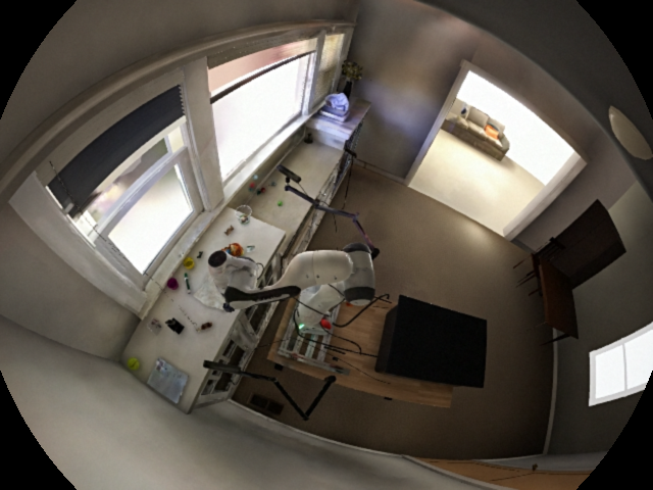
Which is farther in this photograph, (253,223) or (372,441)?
(372,441)

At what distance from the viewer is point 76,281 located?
512 millimetres

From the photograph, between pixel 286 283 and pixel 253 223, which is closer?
pixel 286 283

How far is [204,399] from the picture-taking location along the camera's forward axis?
1.053m

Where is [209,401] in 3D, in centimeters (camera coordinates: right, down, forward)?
(-72.3, 96.9, 114.9)

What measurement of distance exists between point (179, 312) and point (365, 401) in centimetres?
176.5

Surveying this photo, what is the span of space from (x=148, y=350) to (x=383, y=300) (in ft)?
4.631

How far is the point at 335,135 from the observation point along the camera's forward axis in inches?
86.17

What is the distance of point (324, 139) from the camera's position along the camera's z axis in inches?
90.12

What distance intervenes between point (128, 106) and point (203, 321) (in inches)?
38.81

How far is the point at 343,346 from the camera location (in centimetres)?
132.0

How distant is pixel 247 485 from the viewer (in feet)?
1.401

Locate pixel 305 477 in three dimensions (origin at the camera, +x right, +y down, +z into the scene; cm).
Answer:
(-8.5, 94.3, 65.3)

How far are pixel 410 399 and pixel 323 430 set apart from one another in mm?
997

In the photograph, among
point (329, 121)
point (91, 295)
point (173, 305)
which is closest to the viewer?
point (91, 295)

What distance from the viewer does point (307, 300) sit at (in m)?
0.985

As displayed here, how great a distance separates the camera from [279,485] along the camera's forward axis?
0.504 m
